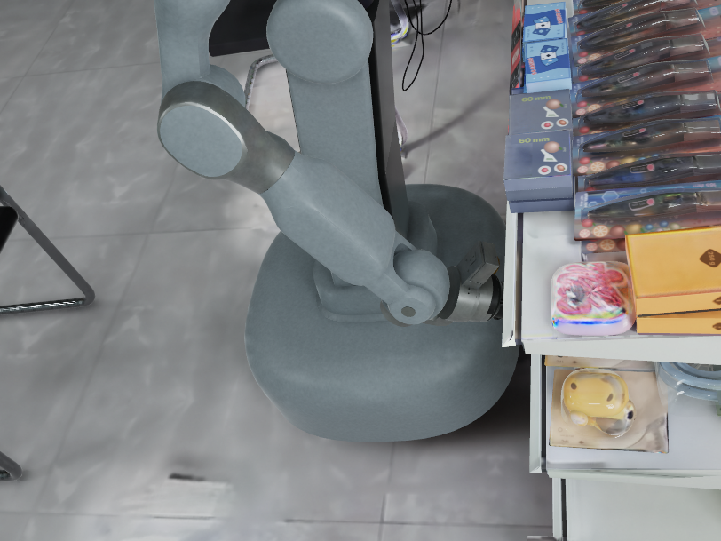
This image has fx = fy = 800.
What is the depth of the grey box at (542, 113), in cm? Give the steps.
Actual span: about 8.2 cm
Endpoints: (508, 112), (571, 114)
Apparent span = sqrt((571 - 508)^2 + (114 - 112)^2) = 63 px
Depth = focal length * actual span / apparent span = 800 * 8.2 / 63 = 104.1 cm
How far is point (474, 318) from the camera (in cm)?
110.1
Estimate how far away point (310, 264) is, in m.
1.677
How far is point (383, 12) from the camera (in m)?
1.195
